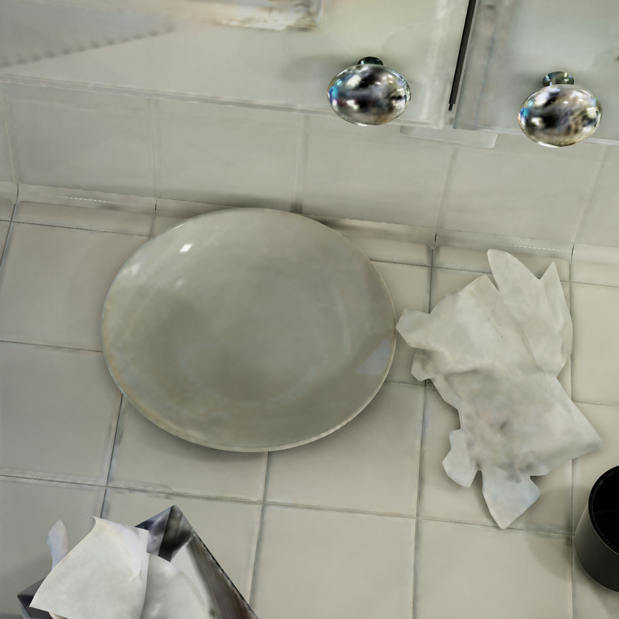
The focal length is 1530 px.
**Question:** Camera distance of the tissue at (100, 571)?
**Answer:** From where the picture was taken, the tissue at (100, 571) is about 34.6 inches away.

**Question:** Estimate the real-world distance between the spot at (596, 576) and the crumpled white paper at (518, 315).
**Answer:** The straight-line distance between the spot at (596, 576) and the crumpled white paper at (518, 315) is 8.1 inches.

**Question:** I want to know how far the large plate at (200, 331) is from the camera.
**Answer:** The large plate at (200, 331) is at a depth of 45.5 inches.

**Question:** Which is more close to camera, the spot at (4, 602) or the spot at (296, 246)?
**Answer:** Measured from the camera, the closer of the spot at (4, 602) and the spot at (296, 246) is the spot at (4, 602).

